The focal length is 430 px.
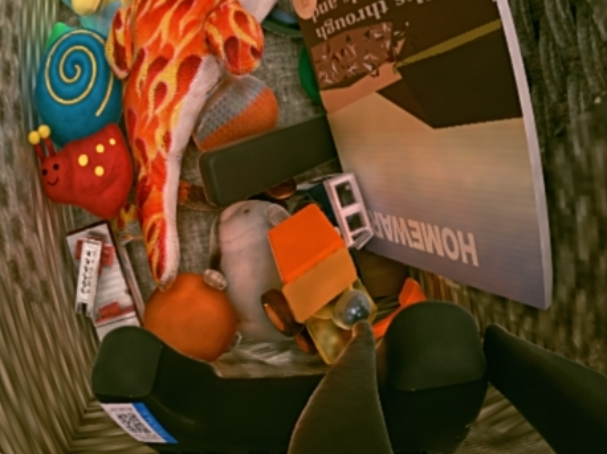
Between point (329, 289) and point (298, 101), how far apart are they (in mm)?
209

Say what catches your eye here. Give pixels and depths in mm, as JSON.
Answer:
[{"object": "orange toy excavator", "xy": [337, 306], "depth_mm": 298}, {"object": "magazine", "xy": [477, 179], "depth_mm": 249}, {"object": "flame patterned plush toy", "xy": [168, 31], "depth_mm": 279}, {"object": "gamepad", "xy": [165, 389], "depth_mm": 156}]

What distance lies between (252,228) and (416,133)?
150 millimetres

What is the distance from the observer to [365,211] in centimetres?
37.5

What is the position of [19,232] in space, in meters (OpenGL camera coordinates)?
(-0.205, -0.007, -0.261)

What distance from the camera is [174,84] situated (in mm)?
293

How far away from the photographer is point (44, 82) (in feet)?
0.900

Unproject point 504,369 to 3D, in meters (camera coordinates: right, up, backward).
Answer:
(0.063, -0.047, -0.121)

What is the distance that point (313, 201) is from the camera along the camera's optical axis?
35.7 centimetres

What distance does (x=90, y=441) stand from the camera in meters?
0.264

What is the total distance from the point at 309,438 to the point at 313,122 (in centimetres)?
31.7

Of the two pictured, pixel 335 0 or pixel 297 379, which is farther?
pixel 335 0

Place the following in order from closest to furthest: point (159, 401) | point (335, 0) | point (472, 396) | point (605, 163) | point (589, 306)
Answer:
point (472, 396) → point (159, 401) → point (605, 163) → point (589, 306) → point (335, 0)

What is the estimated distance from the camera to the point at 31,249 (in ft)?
0.907

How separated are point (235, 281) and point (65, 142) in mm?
183

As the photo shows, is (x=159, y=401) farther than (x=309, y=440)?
Yes

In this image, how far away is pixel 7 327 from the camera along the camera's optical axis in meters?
0.222

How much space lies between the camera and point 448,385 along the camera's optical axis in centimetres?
12.5
